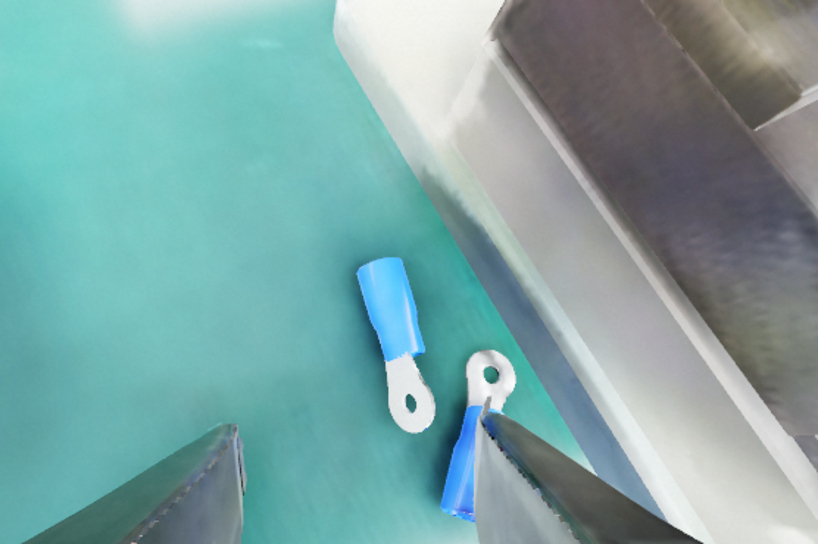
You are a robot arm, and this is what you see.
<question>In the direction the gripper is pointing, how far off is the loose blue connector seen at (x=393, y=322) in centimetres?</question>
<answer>4.5</answer>
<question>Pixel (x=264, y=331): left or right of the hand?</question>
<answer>left</answer>
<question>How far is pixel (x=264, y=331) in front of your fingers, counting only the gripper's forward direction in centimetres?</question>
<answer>4.8</answer>
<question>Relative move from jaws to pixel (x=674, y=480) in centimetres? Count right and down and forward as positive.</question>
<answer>7.3, 3.2, 2.7</answer>
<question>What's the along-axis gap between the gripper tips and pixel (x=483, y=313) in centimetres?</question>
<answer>6.3</answer>
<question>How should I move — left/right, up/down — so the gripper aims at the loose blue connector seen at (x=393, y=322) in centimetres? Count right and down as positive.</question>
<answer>0.7, 0.0</answer>
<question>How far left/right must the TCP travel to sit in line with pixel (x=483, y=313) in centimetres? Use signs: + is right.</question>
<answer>3.3</answer>
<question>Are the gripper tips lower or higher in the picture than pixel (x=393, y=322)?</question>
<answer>lower</answer>
